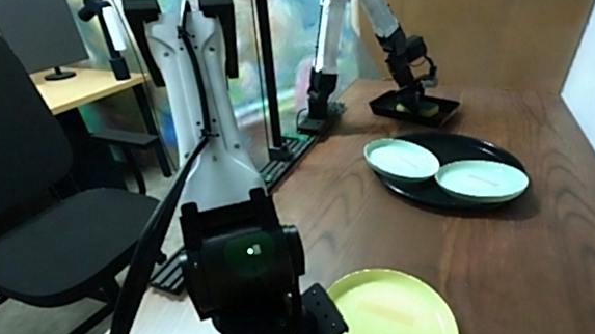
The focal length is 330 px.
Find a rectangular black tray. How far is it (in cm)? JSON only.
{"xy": [389, 107], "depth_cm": 118.4}
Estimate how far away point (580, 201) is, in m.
0.717
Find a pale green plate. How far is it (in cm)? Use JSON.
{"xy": [411, 157], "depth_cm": 87.8}
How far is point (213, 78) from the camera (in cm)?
27.0
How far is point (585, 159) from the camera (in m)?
0.864
